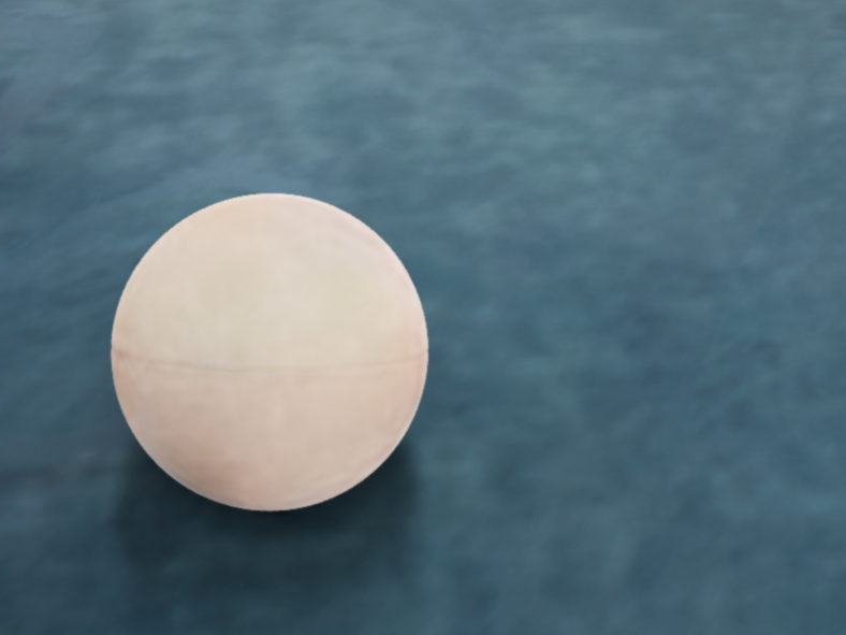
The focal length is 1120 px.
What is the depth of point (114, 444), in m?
0.242
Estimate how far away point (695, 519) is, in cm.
22.8
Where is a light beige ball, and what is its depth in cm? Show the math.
Position in the image: (296, 311)
Opposite edges: (110, 351), (427, 351)
Size in the image = 427 - 110 = 317 px
True size ~ 5.9 cm
Distance from the camera = focal length * true size / size in the image = 1120 * 5.9 / 317 = 20.8 cm
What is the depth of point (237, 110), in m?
0.367
